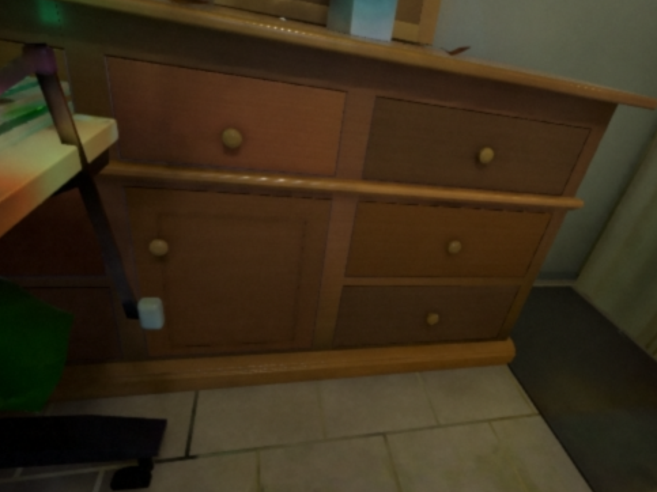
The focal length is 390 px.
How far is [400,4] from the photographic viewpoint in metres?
0.984

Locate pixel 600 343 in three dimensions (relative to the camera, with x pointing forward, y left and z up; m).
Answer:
(1.369, -1.051, -0.374)

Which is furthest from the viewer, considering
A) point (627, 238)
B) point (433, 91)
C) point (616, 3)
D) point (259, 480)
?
point (627, 238)

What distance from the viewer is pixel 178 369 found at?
102.9cm

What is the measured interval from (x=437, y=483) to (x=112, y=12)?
1125mm

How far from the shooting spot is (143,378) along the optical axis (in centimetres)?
101.2

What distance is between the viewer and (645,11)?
3.817 feet

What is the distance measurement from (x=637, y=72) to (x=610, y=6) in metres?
0.282

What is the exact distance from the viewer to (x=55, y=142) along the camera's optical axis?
0.442m

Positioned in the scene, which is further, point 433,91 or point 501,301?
point 501,301

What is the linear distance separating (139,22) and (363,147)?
43.2cm

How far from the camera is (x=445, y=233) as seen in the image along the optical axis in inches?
37.97

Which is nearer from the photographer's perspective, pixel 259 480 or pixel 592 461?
pixel 259 480

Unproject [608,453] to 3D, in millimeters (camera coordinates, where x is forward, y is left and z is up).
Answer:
(974, -775, -571)

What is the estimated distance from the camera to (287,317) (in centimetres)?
103.3

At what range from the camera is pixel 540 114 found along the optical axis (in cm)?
83.5

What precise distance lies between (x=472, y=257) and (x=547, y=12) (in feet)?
2.658
